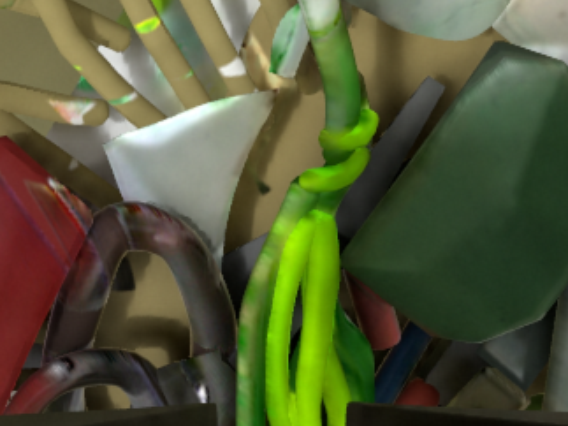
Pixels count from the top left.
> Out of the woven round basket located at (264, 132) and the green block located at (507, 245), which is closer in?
The nearer one is the green block.
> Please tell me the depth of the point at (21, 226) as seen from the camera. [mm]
About 151 mm.
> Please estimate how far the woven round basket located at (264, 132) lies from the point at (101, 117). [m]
Roughly 0.044 m in a straight line.
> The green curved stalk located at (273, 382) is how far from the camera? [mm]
162 mm, roughly.
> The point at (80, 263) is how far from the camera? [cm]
16.0 cm, roughly.
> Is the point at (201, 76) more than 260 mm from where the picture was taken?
No.
